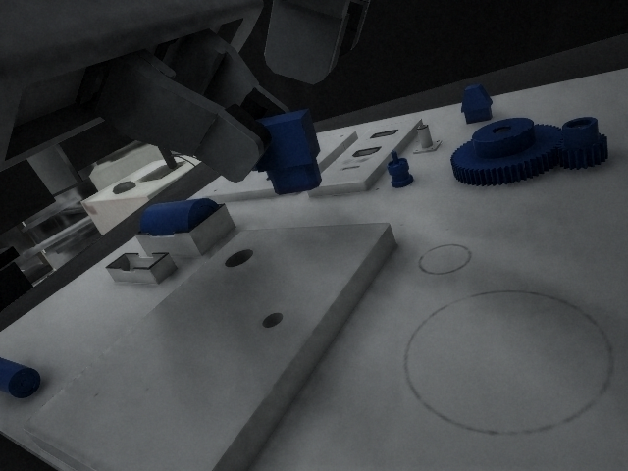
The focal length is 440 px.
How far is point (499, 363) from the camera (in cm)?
14.1
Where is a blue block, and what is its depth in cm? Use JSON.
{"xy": [474, 94], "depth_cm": 33.0}
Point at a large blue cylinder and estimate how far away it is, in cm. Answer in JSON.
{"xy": [172, 216], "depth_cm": 31.2}
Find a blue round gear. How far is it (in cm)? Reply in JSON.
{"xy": [487, 167], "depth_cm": 24.4}
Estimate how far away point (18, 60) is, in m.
0.090
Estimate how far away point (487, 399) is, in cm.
13.1
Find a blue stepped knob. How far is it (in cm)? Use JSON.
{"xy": [400, 175], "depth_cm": 28.3}
